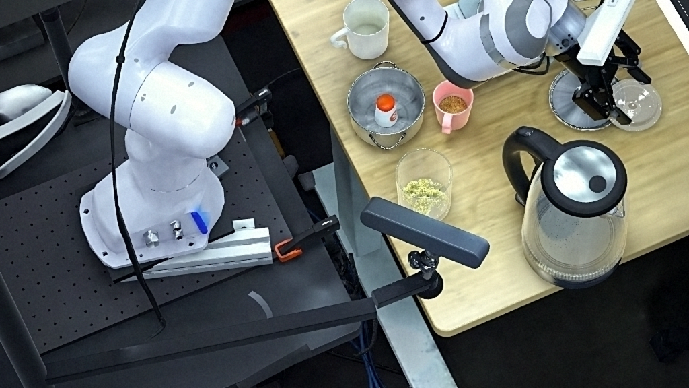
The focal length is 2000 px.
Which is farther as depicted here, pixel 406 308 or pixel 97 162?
pixel 406 308

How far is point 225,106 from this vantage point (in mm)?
2778

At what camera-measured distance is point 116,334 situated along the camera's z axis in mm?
3091

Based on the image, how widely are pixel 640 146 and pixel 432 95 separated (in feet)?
1.109

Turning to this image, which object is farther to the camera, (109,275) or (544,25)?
(109,275)

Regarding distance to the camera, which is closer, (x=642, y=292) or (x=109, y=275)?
(x=109, y=275)

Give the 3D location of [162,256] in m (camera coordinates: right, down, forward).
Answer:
(-0.279, 0.097, 3.077)

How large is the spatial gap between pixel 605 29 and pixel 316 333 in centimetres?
63.7

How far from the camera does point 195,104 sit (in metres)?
2.760

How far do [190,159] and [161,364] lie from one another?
1.139 feet

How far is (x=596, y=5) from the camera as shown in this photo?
324.6 cm

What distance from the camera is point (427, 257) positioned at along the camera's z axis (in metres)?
2.681

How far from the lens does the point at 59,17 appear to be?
305.6cm

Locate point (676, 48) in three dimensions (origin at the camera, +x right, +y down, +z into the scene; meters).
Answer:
(0.531, -0.232, 3.203)

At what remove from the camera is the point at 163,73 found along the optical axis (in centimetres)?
278.5

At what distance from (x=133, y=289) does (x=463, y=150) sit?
558mm

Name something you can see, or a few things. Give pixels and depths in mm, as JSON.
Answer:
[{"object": "white curved equipment", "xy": [33, 106], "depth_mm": 3199}, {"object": "kettle", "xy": [572, 250], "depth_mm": 2911}, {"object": "white mug", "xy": [372, 37], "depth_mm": 3149}, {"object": "steel pot", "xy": [362, 96], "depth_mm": 3182}, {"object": "pink mug", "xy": [440, 89], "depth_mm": 3128}]

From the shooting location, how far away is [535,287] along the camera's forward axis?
3029 mm
